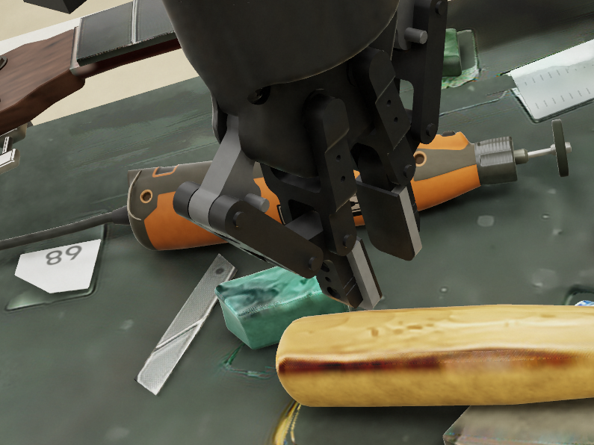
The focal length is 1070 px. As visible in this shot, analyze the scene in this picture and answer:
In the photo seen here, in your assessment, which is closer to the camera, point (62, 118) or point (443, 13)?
point (443, 13)

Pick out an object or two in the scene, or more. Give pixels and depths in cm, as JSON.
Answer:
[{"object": "small steel ruler", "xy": [575, 73], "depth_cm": 62.4}, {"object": "white card", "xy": [75, 265], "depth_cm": 62.0}, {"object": "yellow handle", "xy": [536, 348], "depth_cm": 42.0}]

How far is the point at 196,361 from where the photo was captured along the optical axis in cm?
54.7

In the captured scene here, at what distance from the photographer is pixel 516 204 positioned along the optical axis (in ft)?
1.851

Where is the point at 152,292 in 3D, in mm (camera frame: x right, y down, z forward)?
(-80, 38, 592)

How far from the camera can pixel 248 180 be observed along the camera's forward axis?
0.353 metres

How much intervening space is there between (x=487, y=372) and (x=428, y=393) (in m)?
0.032

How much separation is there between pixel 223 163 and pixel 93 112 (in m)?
0.407

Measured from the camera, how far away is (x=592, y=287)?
51.2cm

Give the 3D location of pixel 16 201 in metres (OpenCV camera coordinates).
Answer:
(-0.178, -0.014, 0.685)

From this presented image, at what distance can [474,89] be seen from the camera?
64.1 cm

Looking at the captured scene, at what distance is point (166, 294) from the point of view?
587mm

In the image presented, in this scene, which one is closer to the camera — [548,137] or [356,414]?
[356,414]

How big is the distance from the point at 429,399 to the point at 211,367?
0.132 meters

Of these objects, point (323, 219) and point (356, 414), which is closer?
point (323, 219)

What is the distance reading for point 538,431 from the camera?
1.435ft

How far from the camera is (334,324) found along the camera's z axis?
1.556 feet

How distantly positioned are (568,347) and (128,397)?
0.760 feet
